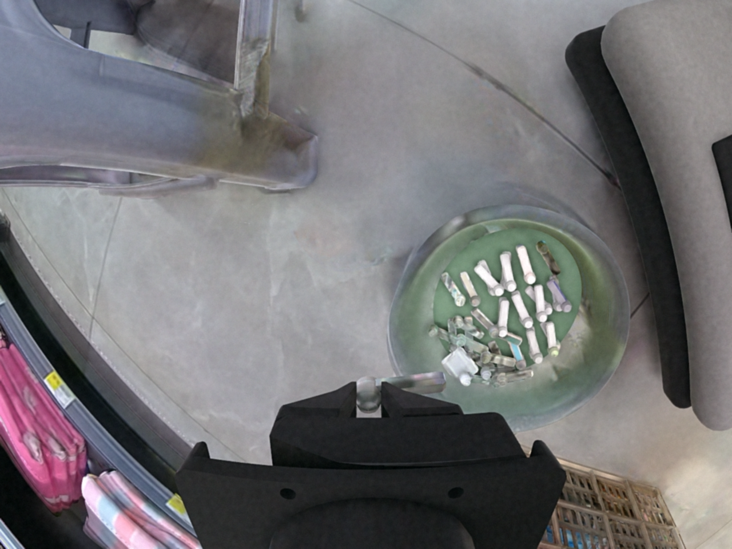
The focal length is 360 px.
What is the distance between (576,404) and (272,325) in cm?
44.9

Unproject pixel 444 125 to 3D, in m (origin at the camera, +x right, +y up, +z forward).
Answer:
(0.097, 0.185, 0.419)

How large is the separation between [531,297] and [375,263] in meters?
0.213

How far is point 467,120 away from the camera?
0.411m

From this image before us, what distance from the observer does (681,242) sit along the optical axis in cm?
24.9

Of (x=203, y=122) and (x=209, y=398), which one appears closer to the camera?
(x=203, y=122)

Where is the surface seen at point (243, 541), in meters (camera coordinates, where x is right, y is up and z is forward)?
(-0.034, -0.075, 0.079)

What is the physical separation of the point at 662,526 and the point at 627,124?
63.7 cm

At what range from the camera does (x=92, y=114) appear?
0.177 meters

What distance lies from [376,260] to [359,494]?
1.368 feet

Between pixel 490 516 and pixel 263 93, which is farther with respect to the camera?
pixel 263 93

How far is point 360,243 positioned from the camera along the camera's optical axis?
0.485 metres

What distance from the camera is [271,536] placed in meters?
0.078

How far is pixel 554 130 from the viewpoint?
0.386 metres

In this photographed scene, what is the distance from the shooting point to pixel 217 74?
0.469 m

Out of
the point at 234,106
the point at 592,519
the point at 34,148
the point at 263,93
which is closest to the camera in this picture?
the point at 34,148

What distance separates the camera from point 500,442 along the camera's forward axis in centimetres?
8.5
